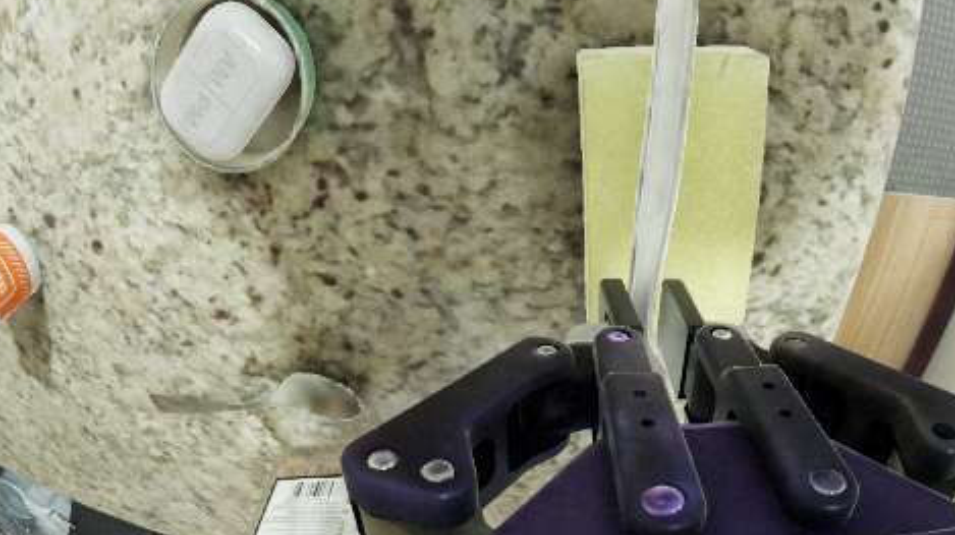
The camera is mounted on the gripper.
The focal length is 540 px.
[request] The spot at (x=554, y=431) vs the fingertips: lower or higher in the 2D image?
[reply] The spot at (x=554, y=431) is lower in the 2D image.
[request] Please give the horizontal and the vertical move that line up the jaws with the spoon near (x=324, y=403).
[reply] Shift it 14.8 cm left and 9.4 cm down.
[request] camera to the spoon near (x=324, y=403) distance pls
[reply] About 26.8 cm.
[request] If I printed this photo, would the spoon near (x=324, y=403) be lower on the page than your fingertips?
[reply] Yes.
